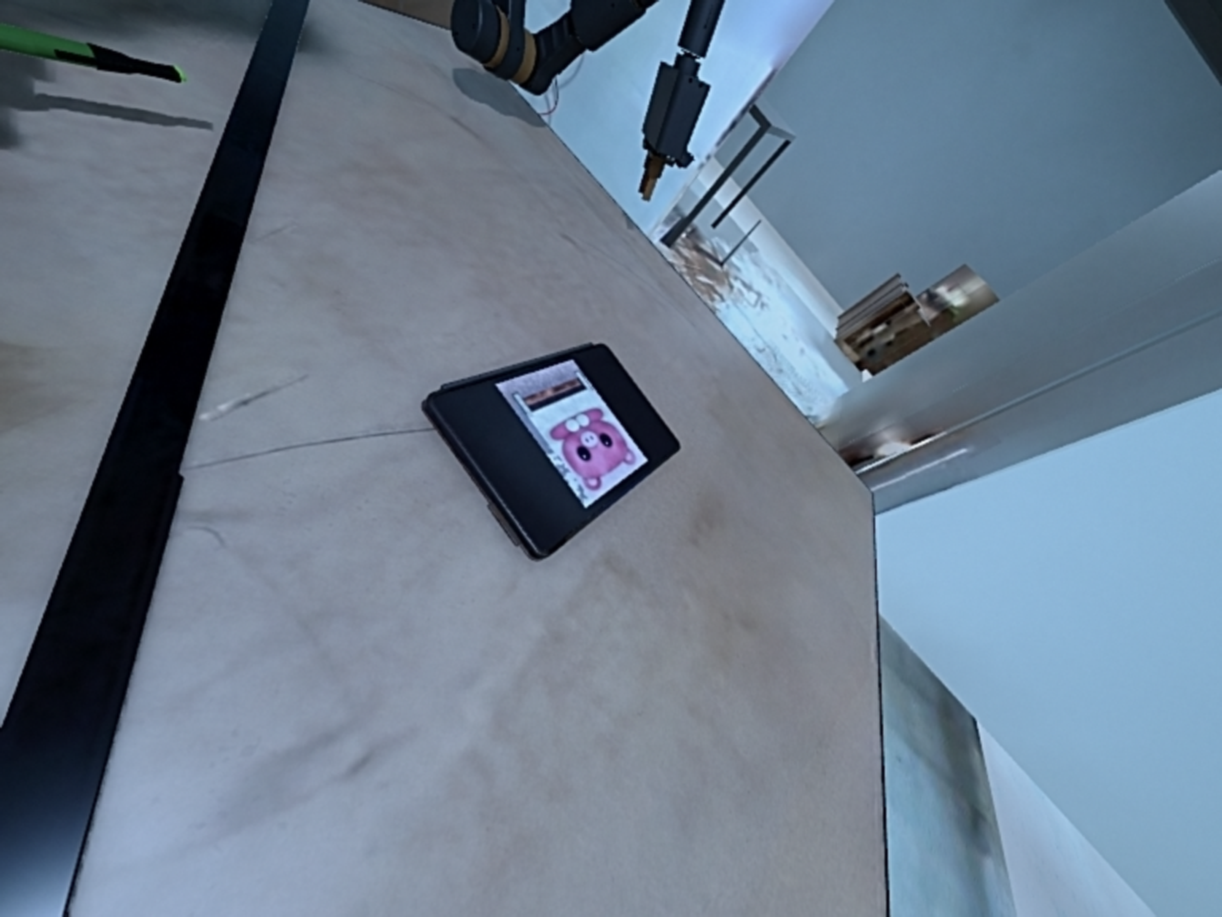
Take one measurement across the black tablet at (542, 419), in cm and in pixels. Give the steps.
Physical size ~ 16.8 cm
Edges: (503, 367), (607, 507)
Size in pixels = sqrt((607 - 503)**2 + (507 - 367)**2) = 174 px
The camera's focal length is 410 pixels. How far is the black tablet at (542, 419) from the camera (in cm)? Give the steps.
Depth = focal length * physical size / size in pixels = 410 * 16.8 / 174 = 39.6 cm
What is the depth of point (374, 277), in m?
0.38
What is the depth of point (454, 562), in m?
0.30
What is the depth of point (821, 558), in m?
0.62
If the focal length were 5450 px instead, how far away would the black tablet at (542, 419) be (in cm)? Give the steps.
Depth = focal length * physical size / size in pixels = 5450 * 16.8 / 174 = 526.2 cm
